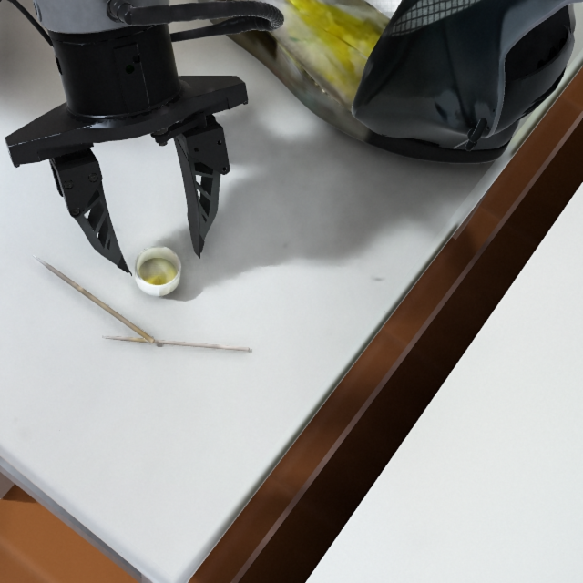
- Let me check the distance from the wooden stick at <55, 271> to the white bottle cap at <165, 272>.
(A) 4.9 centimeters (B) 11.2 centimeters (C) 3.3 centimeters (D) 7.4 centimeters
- D
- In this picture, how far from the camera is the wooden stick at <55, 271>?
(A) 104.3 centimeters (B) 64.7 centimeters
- B
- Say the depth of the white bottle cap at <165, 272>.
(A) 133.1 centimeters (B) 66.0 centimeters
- B
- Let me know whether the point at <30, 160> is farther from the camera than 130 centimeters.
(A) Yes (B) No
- B
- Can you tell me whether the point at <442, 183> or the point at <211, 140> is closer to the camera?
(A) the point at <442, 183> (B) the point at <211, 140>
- B
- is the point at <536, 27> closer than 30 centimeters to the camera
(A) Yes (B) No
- B
